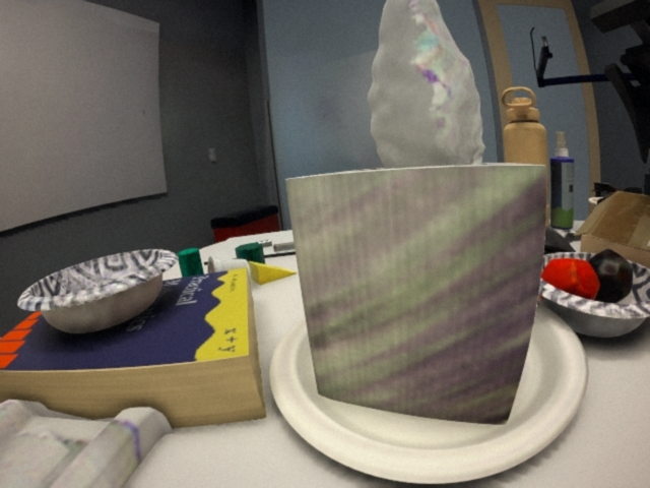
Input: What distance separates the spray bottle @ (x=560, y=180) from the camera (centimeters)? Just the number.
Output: 44.7
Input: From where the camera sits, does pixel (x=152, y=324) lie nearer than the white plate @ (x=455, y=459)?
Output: no
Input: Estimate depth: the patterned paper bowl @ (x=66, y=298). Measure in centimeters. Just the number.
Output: 14.2
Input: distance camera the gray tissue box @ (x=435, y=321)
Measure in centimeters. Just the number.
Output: 12.6
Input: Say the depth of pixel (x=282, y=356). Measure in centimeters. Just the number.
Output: 19.6
